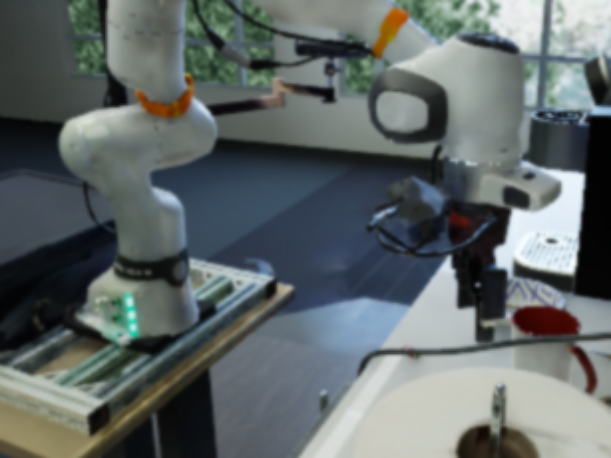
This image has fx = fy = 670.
Q1. Based on this photo, what's the distance between the point at x=482, y=58 and the point at x=438, y=82, in cm?
A1. 5.7cm

Q2. How much is the distance from the point at x=574, y=216 to the point at x=530, y=279, in cm?
A2. 48.3cm

Q3. depth from camera for the point at x=532, y=192
Report lengths in cm.
A3. 67.9cm

Q4. Say the depth of the point at x=530, y=279. Report lengths in cm.
A4. 115.3cm

Q5. Tell me if the point at x=482, y=58 is farther away than the point at x=574, y=216. Reply YES or NO.
A5. NO

